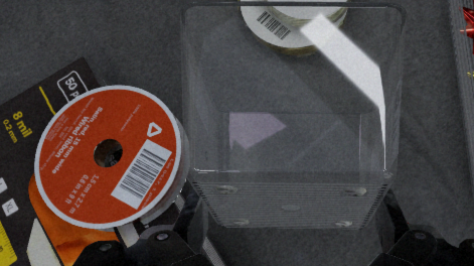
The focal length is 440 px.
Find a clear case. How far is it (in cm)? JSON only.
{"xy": [301, 78], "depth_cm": 17.5}
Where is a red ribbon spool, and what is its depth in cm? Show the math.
Pixel: (71, 181)
Endpoints: (104, 86), (113, 231)
Apparent size = sqrt((113 - 104)^2 + (231 - 86)^2) = 145 px
True size ≈ 10.2 cm
Distance from the camera = focal length * true size / apparent size = 440 * 10.2 / 145 = 31.0 cm
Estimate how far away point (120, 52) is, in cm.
41.1
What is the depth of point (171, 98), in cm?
40.0
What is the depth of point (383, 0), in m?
0.422
